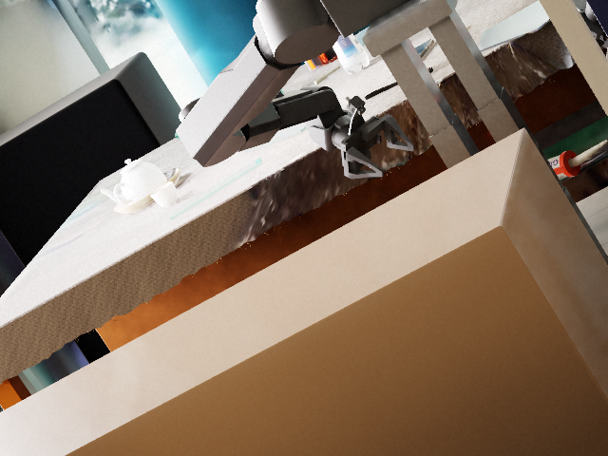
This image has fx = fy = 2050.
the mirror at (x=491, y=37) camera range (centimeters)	424
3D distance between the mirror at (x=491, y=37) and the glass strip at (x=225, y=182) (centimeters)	68
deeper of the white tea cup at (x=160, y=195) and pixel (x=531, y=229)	white tea cup at (x=160, y=195)
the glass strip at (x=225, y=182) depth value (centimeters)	448
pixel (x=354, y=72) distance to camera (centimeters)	486
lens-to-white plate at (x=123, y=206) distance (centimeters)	494
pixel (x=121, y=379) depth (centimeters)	296
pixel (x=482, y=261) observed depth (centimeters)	255
